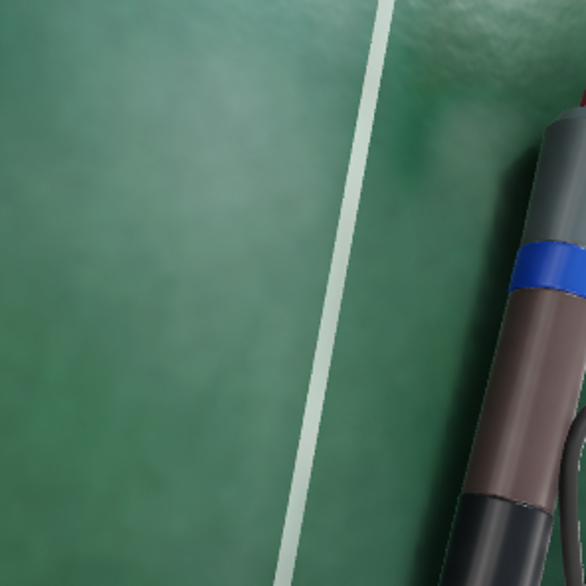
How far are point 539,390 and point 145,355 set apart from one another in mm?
129

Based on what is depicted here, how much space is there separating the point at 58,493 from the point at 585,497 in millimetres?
190

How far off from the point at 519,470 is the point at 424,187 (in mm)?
106

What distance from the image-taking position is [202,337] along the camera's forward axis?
1.194ft

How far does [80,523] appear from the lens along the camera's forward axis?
34.1 cm

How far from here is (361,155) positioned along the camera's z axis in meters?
0.394

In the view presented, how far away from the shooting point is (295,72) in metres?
0.390

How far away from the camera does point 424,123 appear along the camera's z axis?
40.5 cm

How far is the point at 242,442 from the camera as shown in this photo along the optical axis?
363mm

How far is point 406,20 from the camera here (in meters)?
0.409

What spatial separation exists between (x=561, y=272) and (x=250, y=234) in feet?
0.344

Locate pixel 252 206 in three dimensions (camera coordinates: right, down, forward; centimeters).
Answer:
(-1.4, -2.9, 37.7)

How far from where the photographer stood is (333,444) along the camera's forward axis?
0.374 metres

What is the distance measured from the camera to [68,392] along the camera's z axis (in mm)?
346

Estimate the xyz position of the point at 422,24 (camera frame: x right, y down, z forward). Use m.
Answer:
(0.047, -0.096, 0.411)

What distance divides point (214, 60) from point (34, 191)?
77 millimetres

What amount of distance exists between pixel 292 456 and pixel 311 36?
0.145 m

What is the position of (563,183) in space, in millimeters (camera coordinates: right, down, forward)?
(93, -38, 388)
